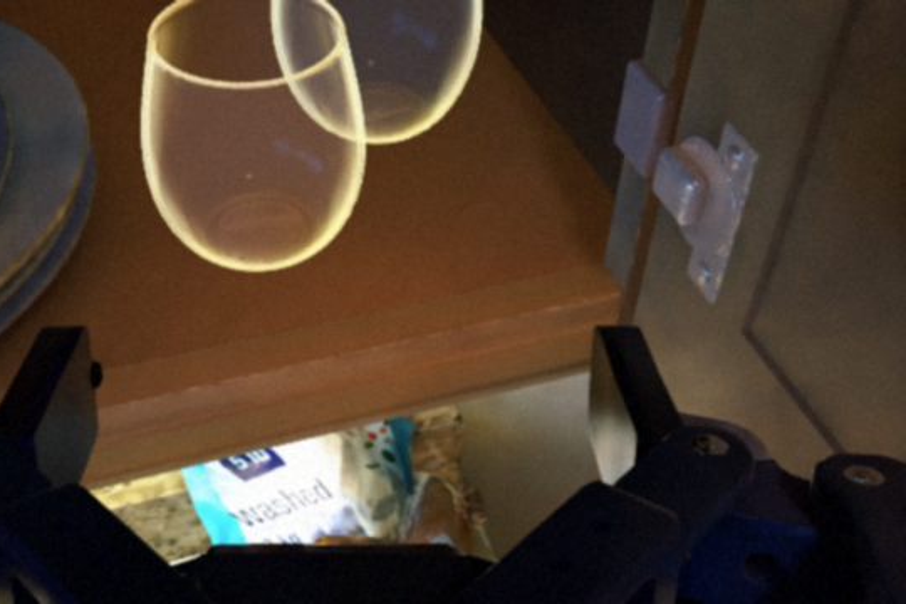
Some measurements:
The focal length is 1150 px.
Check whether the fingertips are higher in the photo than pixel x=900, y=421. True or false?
true
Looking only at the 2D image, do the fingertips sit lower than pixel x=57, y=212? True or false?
true
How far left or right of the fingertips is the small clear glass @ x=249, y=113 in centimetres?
3.4 cm to the left
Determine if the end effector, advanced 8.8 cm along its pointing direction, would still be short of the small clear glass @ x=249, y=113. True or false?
true
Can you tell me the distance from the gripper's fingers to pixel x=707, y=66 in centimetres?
18.6 cm
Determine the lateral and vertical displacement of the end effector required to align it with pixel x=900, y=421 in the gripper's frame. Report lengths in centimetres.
14.0 cm to the right and 5.5 cm down
